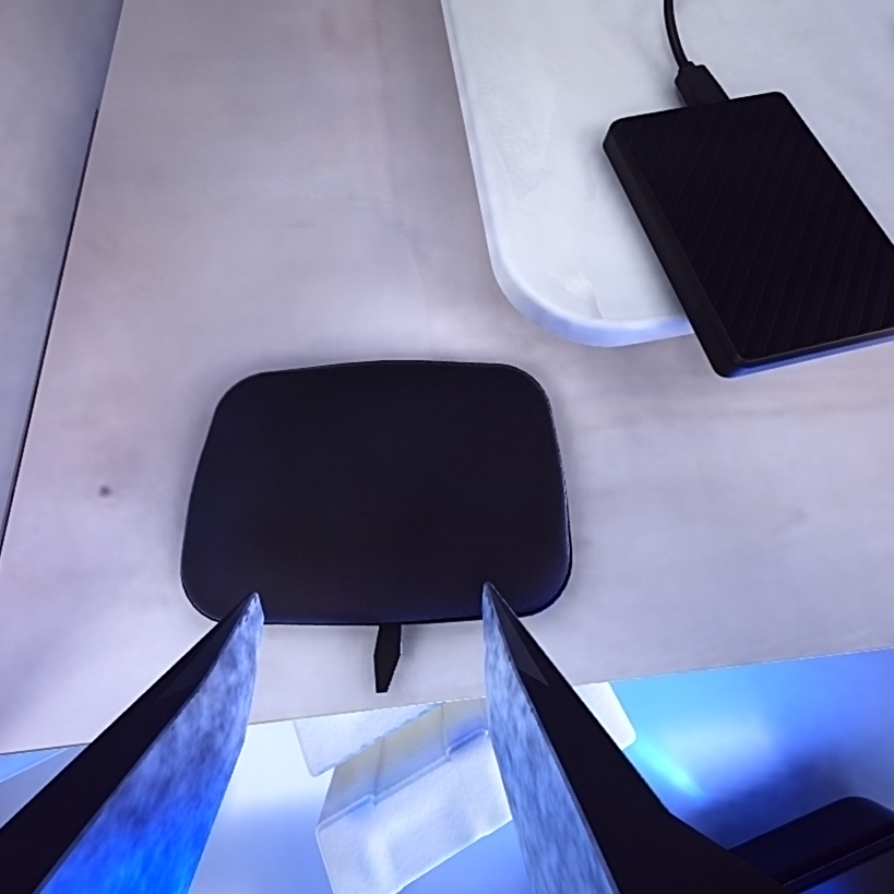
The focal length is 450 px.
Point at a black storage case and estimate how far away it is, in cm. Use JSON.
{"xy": [450, 465], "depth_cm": 17.4}
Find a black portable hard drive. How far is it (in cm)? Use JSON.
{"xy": [752, 195], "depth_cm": 17.3}
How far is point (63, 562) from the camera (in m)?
0.191
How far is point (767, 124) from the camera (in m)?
0.186
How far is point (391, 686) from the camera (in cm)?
17.8
